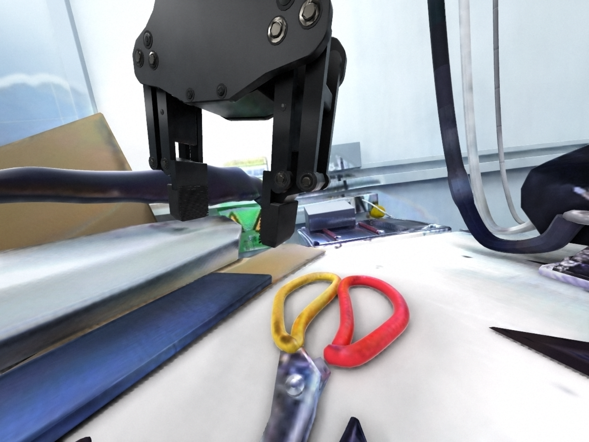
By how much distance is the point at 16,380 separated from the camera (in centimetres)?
10.7

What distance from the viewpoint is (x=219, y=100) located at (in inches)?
2.55

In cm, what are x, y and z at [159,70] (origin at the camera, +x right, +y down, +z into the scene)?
(-5.6, -6.2, 7.4)

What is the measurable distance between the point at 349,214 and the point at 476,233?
27.9 cm

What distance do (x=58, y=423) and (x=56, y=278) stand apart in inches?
6.03

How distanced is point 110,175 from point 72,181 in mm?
37

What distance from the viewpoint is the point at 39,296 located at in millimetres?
153

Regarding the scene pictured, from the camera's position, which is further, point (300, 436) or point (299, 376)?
point (299, 376)

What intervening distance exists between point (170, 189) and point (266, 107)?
0.203 feet

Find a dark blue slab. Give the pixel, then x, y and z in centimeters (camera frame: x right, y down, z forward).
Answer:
(134, 340), at (-11.6, 8.6, 13.0)

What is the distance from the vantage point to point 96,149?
39.8cm

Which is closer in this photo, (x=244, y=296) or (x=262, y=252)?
(x=244, y=296)

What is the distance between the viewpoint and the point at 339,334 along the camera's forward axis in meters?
0.12

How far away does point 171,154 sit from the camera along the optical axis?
87 millimetres

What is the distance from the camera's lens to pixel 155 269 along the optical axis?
0.679 ft

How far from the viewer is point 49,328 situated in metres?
0.14

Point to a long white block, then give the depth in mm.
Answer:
[77, 272], 183 mm

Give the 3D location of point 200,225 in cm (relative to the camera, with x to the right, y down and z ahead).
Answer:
(-16.4, 0.8, 31.3)

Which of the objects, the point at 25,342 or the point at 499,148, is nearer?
the point at 25,342
